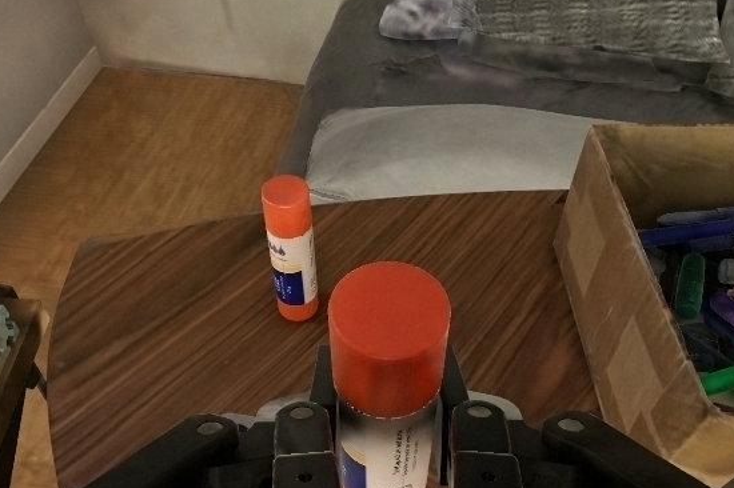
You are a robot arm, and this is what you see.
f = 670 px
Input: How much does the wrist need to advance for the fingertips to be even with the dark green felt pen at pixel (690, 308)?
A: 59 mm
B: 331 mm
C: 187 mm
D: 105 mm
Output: C: 187 mm
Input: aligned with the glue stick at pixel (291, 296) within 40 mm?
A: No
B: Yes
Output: A: No
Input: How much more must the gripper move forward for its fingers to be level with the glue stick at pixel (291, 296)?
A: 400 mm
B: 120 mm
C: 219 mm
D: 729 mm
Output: C: 219 mm
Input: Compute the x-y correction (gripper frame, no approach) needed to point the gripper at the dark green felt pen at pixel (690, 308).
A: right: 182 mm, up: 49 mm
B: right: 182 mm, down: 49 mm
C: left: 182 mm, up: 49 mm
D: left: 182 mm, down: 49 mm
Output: B: right: 182 mm, down: 49 mm
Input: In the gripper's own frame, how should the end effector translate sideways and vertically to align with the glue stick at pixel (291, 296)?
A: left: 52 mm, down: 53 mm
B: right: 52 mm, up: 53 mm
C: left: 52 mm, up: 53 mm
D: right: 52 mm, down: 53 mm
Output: A: left: 52 mm, down: 53 mm
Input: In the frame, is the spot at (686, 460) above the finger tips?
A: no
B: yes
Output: A: no
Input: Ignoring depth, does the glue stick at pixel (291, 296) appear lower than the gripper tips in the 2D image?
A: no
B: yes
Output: A: no
